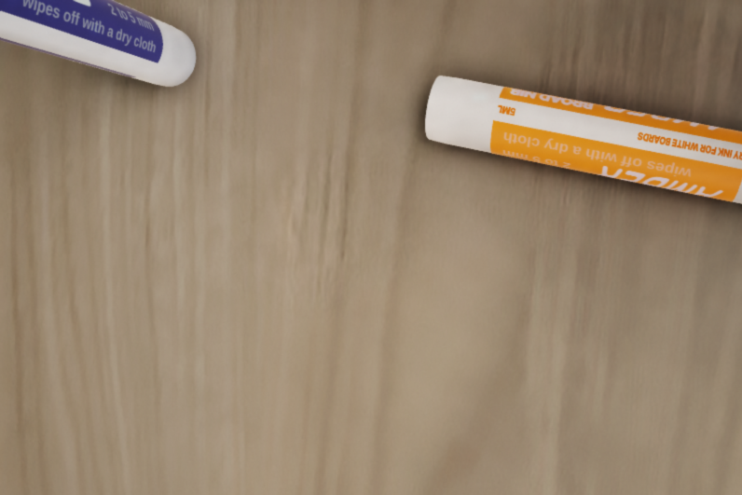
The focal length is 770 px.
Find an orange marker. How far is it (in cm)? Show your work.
Position in the image: (705, 157)
Endpoints: (604, 176), (618, 108)
Apparent size = √((618 − 604)² + (176 − 108)²) = 69 px
Real size ≈ 1.7 cm
Depth = focal length × real size ÷ apparent size = 770 × 1.7 ÷ 69 = 19.0 cm
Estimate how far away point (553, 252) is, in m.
0.211
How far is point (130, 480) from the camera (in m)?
0.237
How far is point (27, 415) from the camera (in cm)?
24.2
